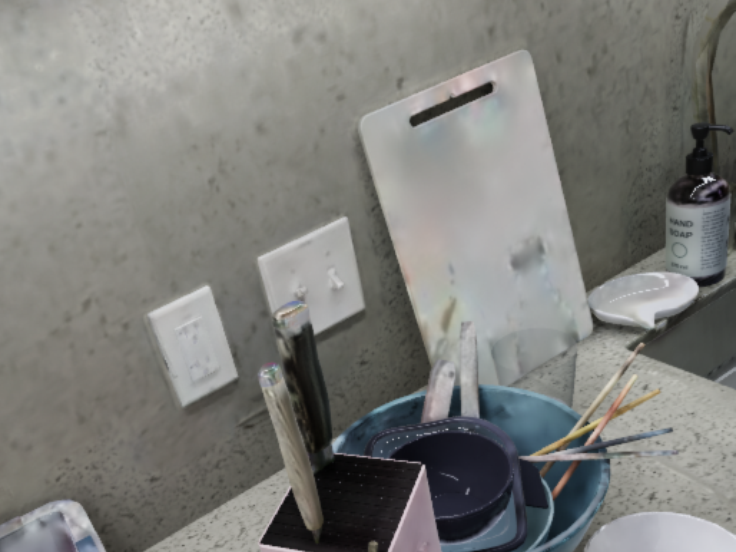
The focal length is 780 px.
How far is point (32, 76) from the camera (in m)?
0.655
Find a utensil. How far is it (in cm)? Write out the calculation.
Position in the image: (471, 357)
Edge pixels: (467, 321), (470, 415)
Apparent size = √((470 − 467)² + (415 − 321)²) = 94 px
Physical size ≈ 9.9 cm
Depth = focal length × physical size / apparent size = 780 × 9.9 / 94 = 82.1 cm
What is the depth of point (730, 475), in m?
0.767
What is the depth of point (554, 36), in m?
0.934
